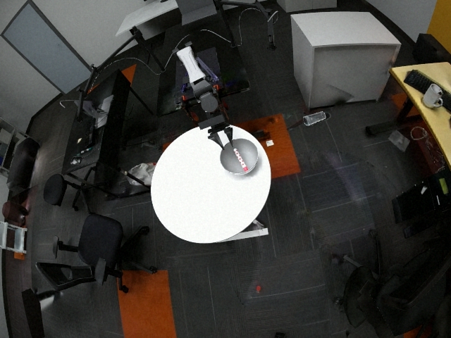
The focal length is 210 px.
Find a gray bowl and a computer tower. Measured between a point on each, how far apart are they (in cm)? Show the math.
Gray bowl: pixel (229, 158), depth ≈ 97.7 cm
Computer tower: pixel (433, 188), depth ≈ 80.1 cm
Difference across the image ≈ 120.5 cm
Depth difference = 97.7 - 80.1 = 17.6 cm
Total distance = sqrt(difference across the image^2 + depth difference^2) = sqrt(120.5^2 + 17.6^2) = 121.8 cm
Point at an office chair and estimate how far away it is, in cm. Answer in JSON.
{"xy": [106, 248], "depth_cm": 128.7}
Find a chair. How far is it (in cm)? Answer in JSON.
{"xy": [59, 189], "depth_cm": 164.4}
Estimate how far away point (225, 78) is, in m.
1.188
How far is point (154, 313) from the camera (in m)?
1.450
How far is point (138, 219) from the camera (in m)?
1.838
